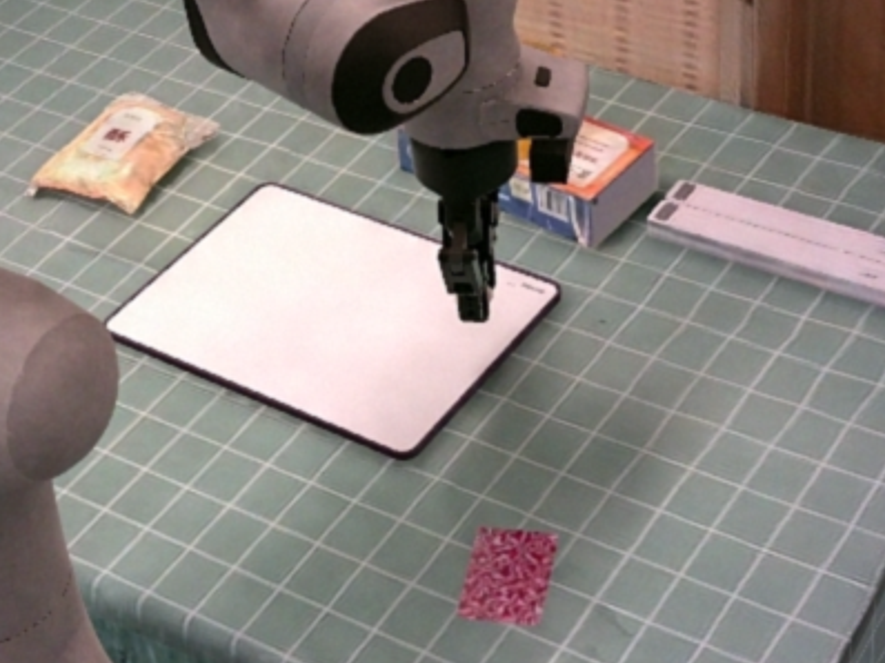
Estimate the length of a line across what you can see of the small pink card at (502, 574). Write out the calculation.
Actual size ≈ 5.7 cm
Opposite edges: (469, 567), (549, 584)
Apparent size = sqrt((549 - 469)^2 + (584 - 567)^2) = 82 px
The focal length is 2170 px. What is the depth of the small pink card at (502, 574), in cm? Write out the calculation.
Depth = focal length * actual size / apparent size = 2170 * 5.7 / 82 = 150.8 cm
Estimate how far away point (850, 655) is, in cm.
143.2
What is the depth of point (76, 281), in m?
1.78
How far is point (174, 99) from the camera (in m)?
1.97
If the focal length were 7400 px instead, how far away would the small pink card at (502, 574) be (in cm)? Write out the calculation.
Depth = focal length * actual size / apparent size = 7400 * 5.7 / 82 = 514.4 cm
